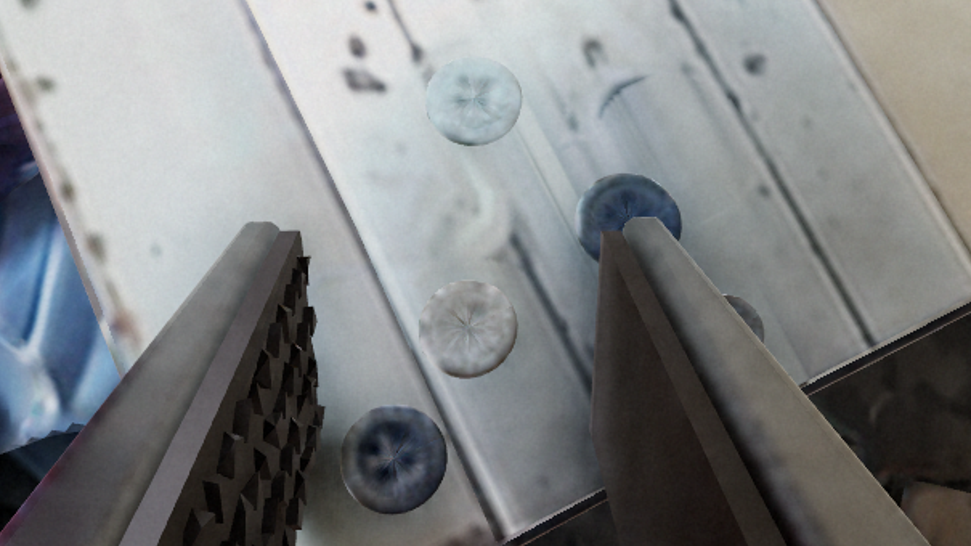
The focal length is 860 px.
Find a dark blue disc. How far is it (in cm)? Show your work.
Position in the image: (406, 448)
Edges: (394, 404), (394, 513)
Span in pixels = 513 - 404 = 109 px
True span ≈ 1.2 cm
Distance from the camera = focal length × true span / span in pixels = 860 × 1.2 / 109 = 9.5 cm
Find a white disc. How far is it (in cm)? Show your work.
Position in the image: (480, 92)
Edges: (425, 101), (521, 101)
Span in pixels = 521 - 425 = 96 px
True span ≈ 1.1 cm
Distance from the camera = focal length × true span / span in pixels = 860 × 1.1 / 96 = 9.9 cm
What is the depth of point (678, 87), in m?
0.106
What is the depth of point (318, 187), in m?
0.104
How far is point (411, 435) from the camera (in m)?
0.096
